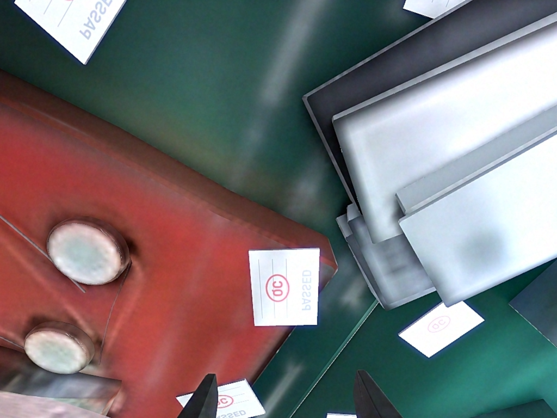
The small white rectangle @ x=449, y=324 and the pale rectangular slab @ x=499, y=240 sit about 9.6 cm from each other.
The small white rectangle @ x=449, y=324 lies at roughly 18.2 cm from the camera.
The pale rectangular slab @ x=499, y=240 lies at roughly 11.4 cm from the camera.
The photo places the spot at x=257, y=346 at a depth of 15.1 cm.
